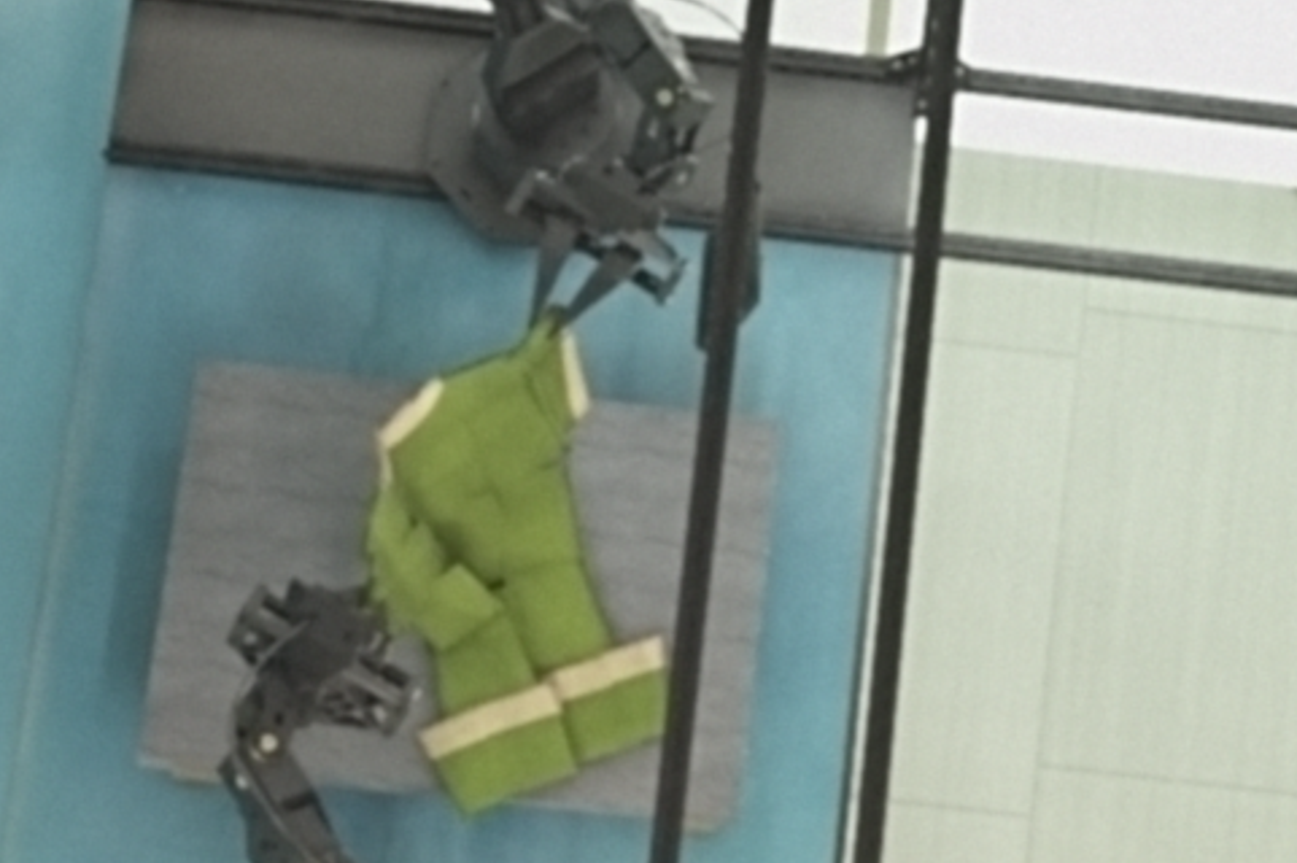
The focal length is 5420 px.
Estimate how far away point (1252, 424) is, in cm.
558.4
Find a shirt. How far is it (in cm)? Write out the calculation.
Location: (462, 475)
Opposite edges: (437, 375), (556, 779)
Size in the image = sqrt((556 - 437)^2 + (779 - 375)^2) = 421 px
True size: about 35.4 cm
Depth = focal length * true size / size in the image = 5420 * 35.4 / 421 = 455.7 cm
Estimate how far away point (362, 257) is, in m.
4.78
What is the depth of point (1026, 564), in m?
5.51
